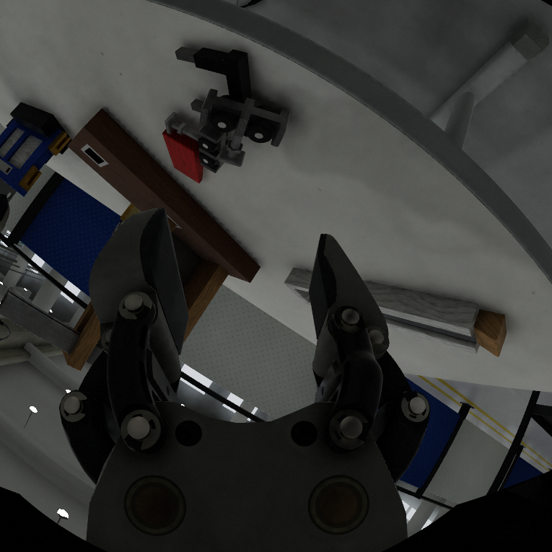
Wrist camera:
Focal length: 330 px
> Guess how far the wood-grain post at x=458, y=316 is from the lens. Answer in centimeters.
19.4 centimetres
> What's the spatial distance between the long grey beam at x=58, y=337 and the door at x=24, y=161? Answer in centimeters.
23.9 centimetres
> Quick one: depth of the wooden structure at x=143, y=174? Answer in centimeters.
27.2 centimetres
> Is the handle at x=240, y=74 or is the door at x=24, y=161 the farther one from the camera?
The door
> Of the long grey beam at x=58, y=337 and the grey wheeled toy at x=227, y=115, which one is farther from the camera?
The long grey beam
> Hey, which is nearer the camera, the spot at x=334, y=81 or the spot at x=66, y=30?
The spot at x=334, y=81
> Depth to the spot at x=331, y=443, please. Answer in centimeters.
6.2 centimetres
